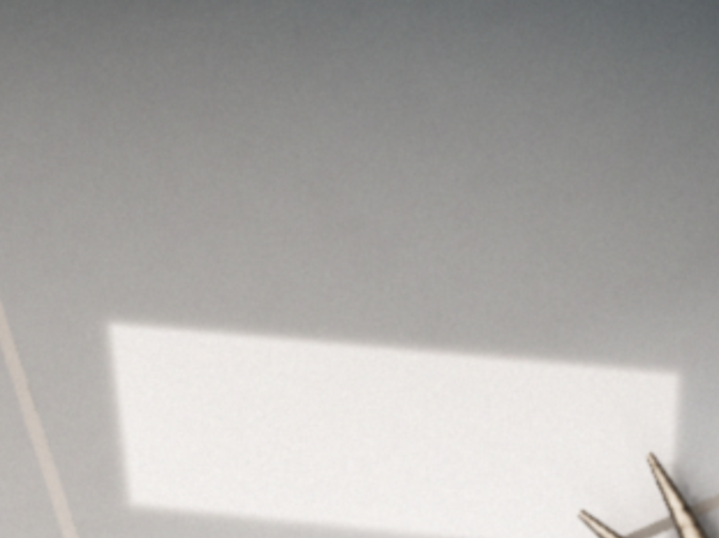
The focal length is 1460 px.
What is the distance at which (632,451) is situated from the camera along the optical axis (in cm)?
33.4

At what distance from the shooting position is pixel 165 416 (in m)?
0.362

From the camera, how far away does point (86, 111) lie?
38.3 cm

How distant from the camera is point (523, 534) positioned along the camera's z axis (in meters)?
0.336

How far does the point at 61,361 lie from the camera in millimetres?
371

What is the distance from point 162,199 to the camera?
1.225 ft

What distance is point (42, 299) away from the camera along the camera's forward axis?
37.5 cm
